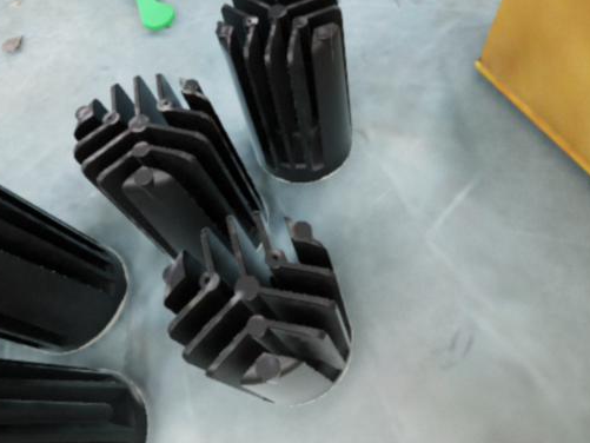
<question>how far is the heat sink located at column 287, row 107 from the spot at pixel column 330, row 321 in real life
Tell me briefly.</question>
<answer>approx 8.9 cm</answer>
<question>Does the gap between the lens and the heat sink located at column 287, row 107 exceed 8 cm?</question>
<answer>yes</answer>
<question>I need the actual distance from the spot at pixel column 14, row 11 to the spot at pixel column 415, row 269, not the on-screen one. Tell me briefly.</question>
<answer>Around 30.0 cm.</answer>
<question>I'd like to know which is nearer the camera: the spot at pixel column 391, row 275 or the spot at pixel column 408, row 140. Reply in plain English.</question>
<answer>The spot at pixel column 391, row 275, by the look of it.</answer>
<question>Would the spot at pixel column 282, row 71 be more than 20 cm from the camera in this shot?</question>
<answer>no</answer>
